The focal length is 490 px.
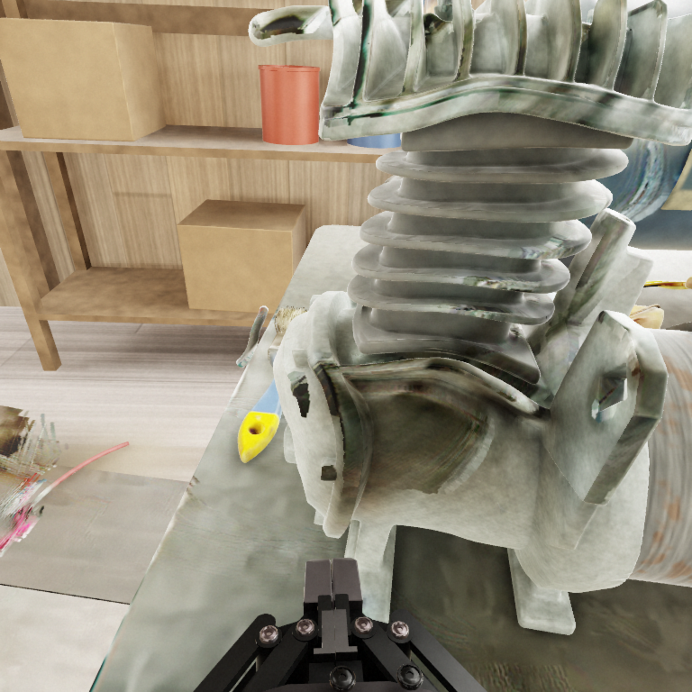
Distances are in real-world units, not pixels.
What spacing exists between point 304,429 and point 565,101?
0.466ft

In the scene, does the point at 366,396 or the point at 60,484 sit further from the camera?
the point at 60,484

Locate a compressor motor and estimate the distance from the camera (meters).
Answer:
[543, 400], 0.194 meters

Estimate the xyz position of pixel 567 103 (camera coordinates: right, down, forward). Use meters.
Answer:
(0.057, -0.063, 0.126)

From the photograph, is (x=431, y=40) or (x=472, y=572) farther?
(x=472, y=572)

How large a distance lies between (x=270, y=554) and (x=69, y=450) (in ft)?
4.149

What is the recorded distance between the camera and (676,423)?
0.619 ft

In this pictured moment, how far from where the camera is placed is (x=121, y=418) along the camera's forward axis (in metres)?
1.423

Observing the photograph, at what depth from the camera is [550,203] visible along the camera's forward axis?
163mm

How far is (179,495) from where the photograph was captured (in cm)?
117.7

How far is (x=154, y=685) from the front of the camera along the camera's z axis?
21.1 centimetres

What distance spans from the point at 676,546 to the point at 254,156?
1269 millimetres

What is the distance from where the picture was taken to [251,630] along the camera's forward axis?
13.3 centimetres

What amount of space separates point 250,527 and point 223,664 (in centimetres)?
16.1

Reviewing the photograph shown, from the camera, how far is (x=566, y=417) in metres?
0.171

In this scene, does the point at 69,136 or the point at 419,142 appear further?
the point at 69,136

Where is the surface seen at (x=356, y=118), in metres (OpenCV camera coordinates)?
(0.003, -0.065, 0.140)

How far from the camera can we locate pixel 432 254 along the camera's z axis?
182mm

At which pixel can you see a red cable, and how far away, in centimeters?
(57, 482), 118.8 centimeters
